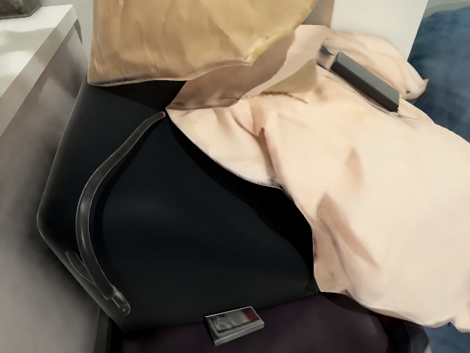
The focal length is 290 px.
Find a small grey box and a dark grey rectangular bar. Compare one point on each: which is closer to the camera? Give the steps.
Small grey box: pixel (249, 321), depth ≈ 29.3 cm
Dark grey rectangular bar: pixel (349, 72), depth ≈ 26.2 cm
Depths: 26.2 < 29.3
Closer to the camera: dark grey rectangular bar
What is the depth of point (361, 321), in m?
0.323
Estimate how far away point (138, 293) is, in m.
0.267
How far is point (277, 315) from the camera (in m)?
0.326
